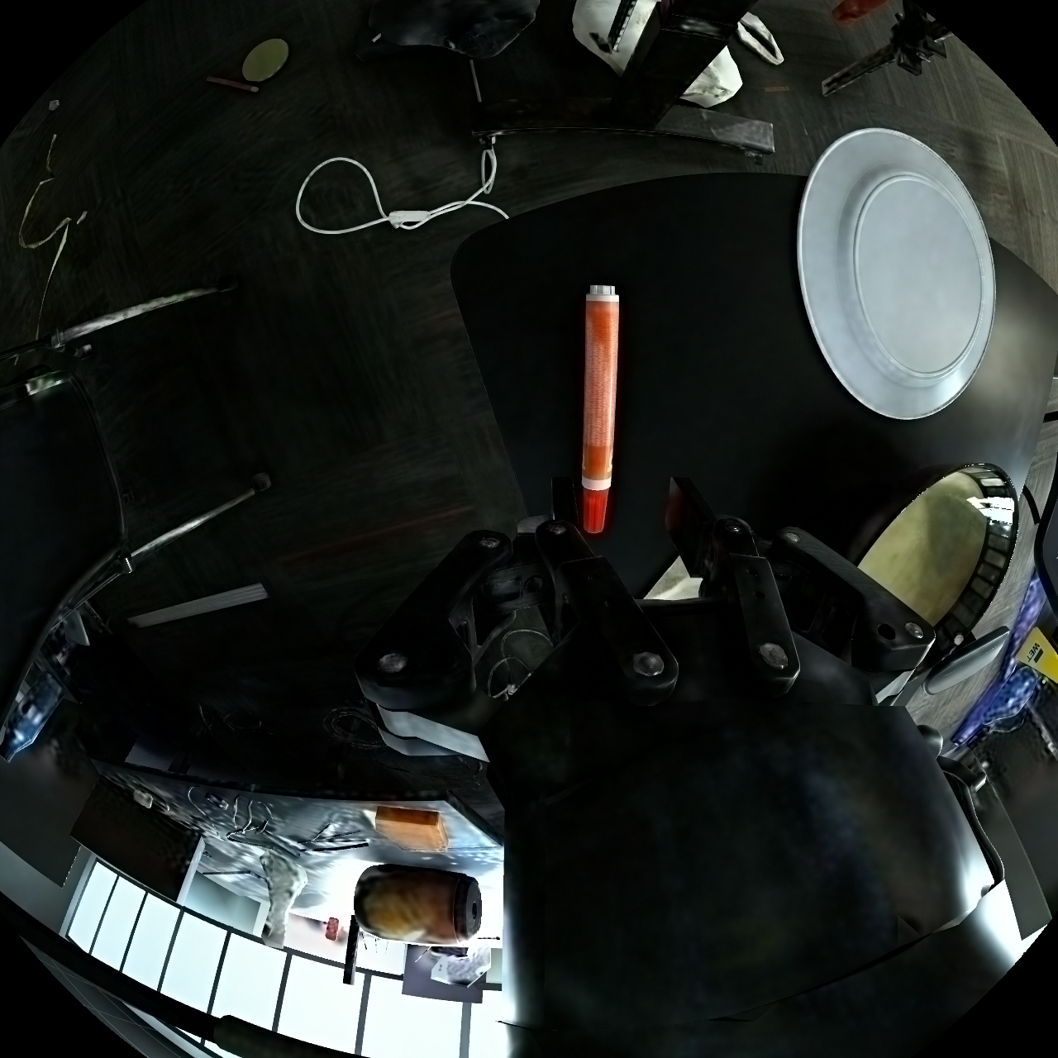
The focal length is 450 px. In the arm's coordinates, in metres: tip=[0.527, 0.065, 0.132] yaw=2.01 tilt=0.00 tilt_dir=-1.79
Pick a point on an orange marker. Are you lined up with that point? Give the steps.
Orange marker: pixel (594, 463)
Going straight down, the gripper lands at: (599, 446)
Error right in the image ≈ -0.002 m
Error up in the image ≈ -0.009 m
Image right, in the arm's axes = (cos(yaw), sin(yaw)) = (cos(2.01), sin(2.01)) = (-0.425, 0.905)
Image up, in the arm's axes = (-sin(yaw), cos(yaw)) = (-0.905, -0.425)
Move = error right × image right + error up × image up = -0.002 × (-0.425, 0.905) + (-0.009) × (-0.905, -0.425) = (0.009, 0.002) m
New position = tip + move = (0.527, 0.065) + (0.009, 0.002) = (0.536, 0.067) m
Length of the move = √(0.009² + 0.002²) = 0.009 m
Lined up (within 0.02 m)? 0.009 < 0.02, so yes
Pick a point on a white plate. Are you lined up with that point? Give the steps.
White plate: pixel (864, 216)
Going straight down, the gripper lands at: (599, 446)
Error right in the image ≈ 0.146 m
Error up in the image ≈ 0.142 m
Image right, in the arm's axes = (cos(yaw), sin(yaw)) = (cos(2.01), sin(2.01)) = (-0.425, 0.905)
Image up, in the arm's axes = (-sin(yaw), cos(yaw)) = (-0.905, -0.425)
Move = error right × image right + error up × image up = 0.146 × (-0.425, 0.905) + 0.142 × (-0.905, -0.425) = (-0.191, 0.072) m
New position = tip + move = (0.527, 0.065) + (-0.191, 0.072) = (0.336, 0.137) m
Length of the move = √((-0.191)² + 0.072²) = 0.204 m
Lined up (within 0.02 m)? 0.204 ≥ 0.02, so no
